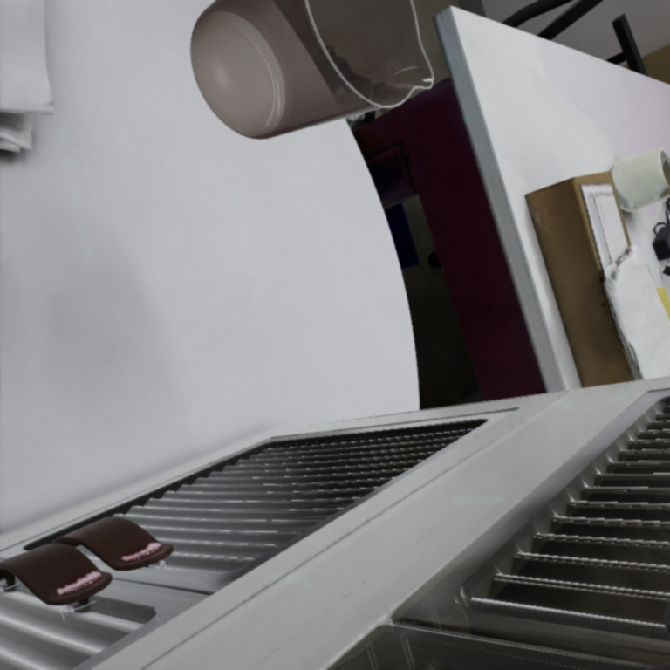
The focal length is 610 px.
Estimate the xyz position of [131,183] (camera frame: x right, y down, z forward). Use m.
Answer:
(-0.156, -0.116, 0.467)

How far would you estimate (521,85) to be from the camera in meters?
1.024

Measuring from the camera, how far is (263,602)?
15.5cm

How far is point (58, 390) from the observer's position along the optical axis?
399 mm

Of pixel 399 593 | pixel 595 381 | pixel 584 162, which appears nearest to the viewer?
pixel 399 593

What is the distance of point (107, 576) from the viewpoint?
0.208m

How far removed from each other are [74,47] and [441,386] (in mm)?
1683

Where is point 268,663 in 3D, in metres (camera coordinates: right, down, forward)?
(-0.014, 0.067, 0.124)

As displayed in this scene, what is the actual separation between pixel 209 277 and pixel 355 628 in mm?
404

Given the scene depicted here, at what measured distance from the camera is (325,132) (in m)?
0.646

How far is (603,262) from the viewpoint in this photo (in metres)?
0.915

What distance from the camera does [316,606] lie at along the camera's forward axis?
144 mm

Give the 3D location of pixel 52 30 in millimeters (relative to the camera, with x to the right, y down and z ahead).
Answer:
(-206, -222, 445)

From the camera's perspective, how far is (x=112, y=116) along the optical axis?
0.467 m

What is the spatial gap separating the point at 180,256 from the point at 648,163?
3.504 feet

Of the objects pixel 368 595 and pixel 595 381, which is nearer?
pixel 368 595

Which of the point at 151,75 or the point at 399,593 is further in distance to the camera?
the point at 151,75

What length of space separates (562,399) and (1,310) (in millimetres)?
336

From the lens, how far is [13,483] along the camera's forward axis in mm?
369

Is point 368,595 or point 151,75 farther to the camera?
point 151,75

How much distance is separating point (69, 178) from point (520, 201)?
2.280 ft

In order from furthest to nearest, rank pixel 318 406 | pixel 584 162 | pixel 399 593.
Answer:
pixel 584 162
pixel 318 406
pixel 399 593

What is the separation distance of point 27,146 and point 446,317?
1.798 m
